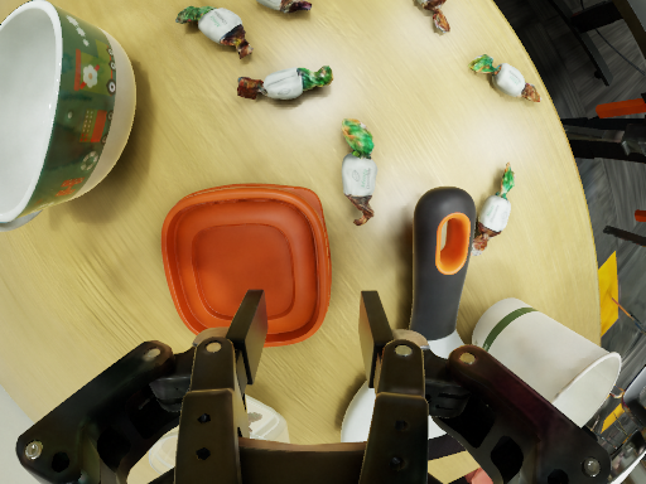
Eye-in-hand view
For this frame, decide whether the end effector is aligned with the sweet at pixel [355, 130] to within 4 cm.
nope
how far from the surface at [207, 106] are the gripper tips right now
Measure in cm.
The surface at [207, 106] sits 13.6 cm from the gripper's fingertips.
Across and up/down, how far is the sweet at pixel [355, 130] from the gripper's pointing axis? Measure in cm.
To line the gripper up with the sweet at pixel [355, 130] in its own frame, it should move 2.3 cm right and 7.8 cm up.
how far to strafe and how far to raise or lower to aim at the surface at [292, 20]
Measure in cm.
To point right at the surface at [292, 20], I need to shift 1.5 cm left and 15.2 cm up.
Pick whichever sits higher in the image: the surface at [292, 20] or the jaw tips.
In the image, the surface at [292, 20] appears higher than the jaw tips.
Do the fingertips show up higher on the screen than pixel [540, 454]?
Yep.
